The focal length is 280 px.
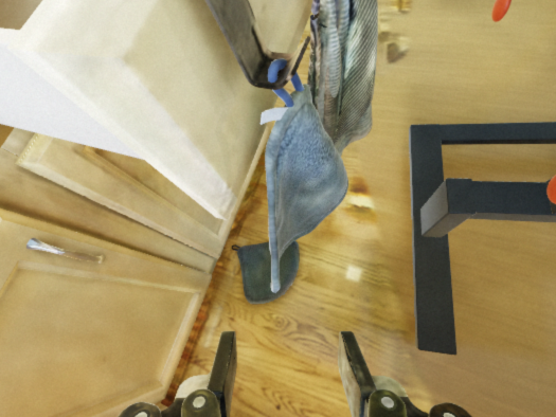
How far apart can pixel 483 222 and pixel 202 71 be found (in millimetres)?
977

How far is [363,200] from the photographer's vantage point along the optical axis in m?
0.94

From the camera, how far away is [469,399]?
0.71 metres

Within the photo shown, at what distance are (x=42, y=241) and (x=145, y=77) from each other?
34.4cm

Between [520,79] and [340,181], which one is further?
[520,79]

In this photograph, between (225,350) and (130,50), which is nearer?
(130,50)

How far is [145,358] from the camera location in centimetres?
60.9

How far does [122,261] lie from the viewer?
0.46 metres

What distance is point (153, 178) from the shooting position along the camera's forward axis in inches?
19.58

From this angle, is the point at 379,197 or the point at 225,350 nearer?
the point at 225,350

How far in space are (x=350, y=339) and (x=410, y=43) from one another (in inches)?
52.03

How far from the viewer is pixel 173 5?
0.345 feet

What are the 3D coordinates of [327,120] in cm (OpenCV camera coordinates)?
(5.8, -10.3, 32.9)

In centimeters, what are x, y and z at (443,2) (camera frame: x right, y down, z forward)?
(68.2, -85.2, 116.8)

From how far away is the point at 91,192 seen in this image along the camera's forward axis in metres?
0.38

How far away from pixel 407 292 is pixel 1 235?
881mm

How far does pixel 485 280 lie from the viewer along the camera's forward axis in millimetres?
797
